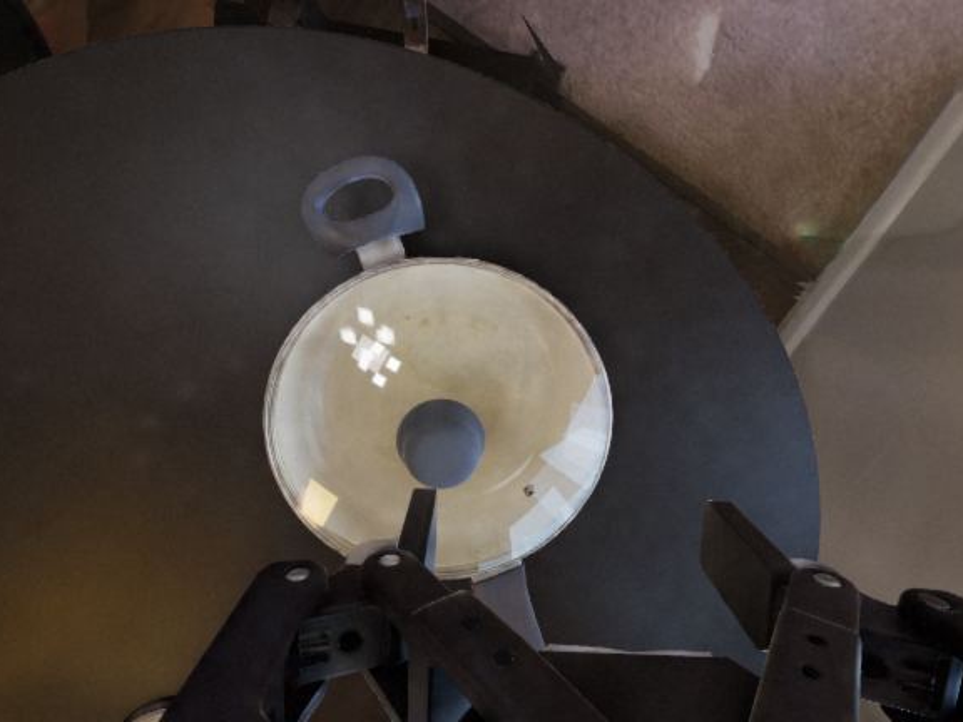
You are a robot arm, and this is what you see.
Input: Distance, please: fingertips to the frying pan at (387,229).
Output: About 25 centimetres.
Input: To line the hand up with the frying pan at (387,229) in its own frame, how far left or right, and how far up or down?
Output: Go 9 centimetres to the left and 10 centimetres up.
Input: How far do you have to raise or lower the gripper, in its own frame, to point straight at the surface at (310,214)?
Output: For the arm to point straight at the surface at (310,214), its up/down shift in the gripper's own frame is 11 centimetres up.
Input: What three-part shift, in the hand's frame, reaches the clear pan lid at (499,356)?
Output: Left: 1 centimetre, up: 1 centimetre, forward: 21 centimetres.
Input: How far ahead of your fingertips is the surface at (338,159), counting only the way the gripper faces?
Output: About 28 centimetres.
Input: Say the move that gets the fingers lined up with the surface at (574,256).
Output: Right: 5 centimetres, up: 8 centimetres.
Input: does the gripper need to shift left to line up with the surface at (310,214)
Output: Yes.
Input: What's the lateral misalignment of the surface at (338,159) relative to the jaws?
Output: Left: 14 centimetres.
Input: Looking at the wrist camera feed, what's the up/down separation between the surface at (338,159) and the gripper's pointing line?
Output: Up: 16 centimetres.
